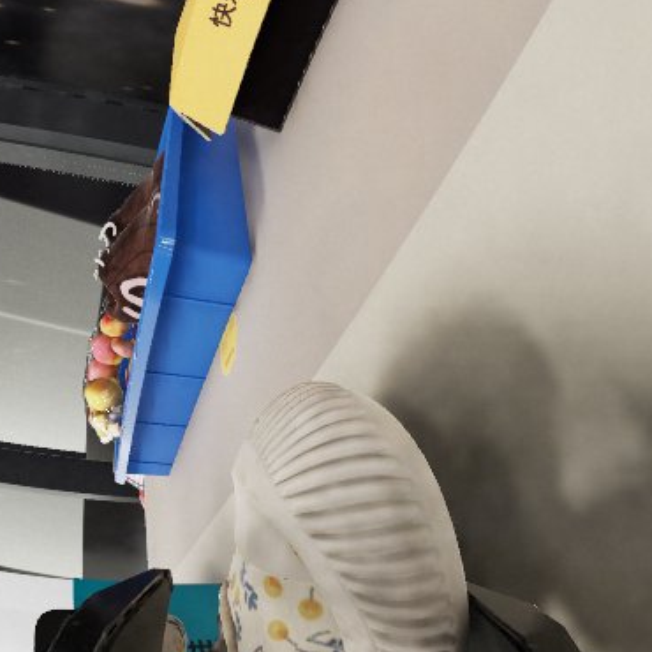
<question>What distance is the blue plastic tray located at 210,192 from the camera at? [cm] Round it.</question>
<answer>33</answer>
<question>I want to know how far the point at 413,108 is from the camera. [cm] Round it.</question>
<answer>15</answer>
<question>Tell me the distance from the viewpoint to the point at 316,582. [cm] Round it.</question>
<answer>8</answer>
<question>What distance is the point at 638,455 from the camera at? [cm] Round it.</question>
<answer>7</answer>
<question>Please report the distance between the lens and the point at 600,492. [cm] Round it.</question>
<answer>8</answer>
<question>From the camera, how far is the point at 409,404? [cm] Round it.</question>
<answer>14</answer>
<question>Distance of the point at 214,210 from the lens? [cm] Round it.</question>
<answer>32</answer>
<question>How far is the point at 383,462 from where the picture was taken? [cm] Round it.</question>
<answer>8</answer>
